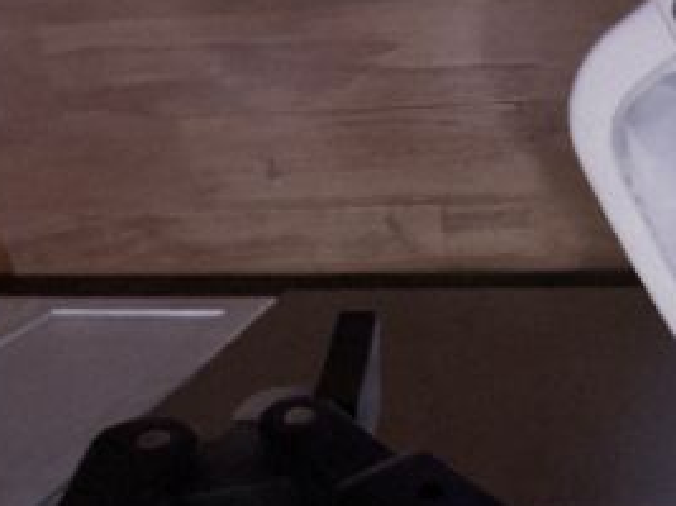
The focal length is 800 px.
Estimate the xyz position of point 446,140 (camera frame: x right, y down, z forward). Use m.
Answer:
(0.173, -0.170, 1.241)

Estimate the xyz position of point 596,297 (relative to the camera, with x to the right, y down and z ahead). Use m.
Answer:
(0.369, 0.062, 1.096)

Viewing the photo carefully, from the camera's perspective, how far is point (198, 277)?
148.2 cm

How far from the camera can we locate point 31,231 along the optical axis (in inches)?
61.84

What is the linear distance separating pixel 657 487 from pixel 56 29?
45.95 inches

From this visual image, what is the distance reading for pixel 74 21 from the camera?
1398mm

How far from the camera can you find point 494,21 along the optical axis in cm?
116.0

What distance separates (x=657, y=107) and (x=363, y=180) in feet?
2.288

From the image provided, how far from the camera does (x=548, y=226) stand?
122.5 cm

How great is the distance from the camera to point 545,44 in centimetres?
114.3

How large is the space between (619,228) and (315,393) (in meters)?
0.549

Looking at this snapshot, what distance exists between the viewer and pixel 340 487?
9.6 cm

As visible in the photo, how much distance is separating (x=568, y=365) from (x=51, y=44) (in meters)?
0.985

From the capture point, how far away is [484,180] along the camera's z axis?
1.239m

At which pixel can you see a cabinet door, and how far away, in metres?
(11, 446), 0.967 metres
